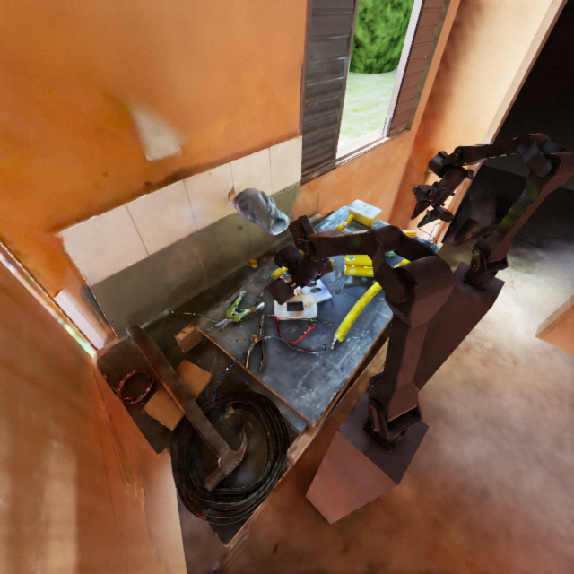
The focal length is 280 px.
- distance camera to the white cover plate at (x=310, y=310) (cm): 79
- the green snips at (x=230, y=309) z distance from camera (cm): 78
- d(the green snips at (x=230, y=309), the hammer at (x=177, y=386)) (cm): 23
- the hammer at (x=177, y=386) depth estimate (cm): 68
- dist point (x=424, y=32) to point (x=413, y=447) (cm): 167
